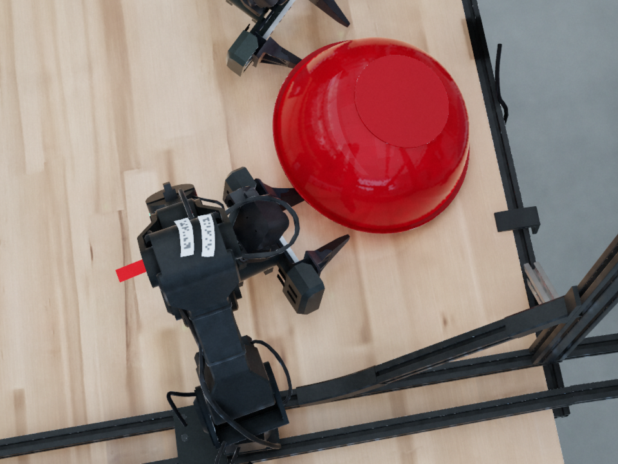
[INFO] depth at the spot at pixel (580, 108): 2.46 meters
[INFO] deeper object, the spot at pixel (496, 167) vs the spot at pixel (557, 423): The spot at pixel (557, 423)
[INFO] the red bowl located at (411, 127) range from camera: 1.34 meters
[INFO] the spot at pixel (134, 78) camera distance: 1.52 meters
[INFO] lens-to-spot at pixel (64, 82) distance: 1.51 meters
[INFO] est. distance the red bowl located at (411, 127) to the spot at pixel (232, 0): 0.30 meters
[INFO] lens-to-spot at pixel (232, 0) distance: 1.46 meters
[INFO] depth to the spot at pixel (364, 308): 1.42 meters
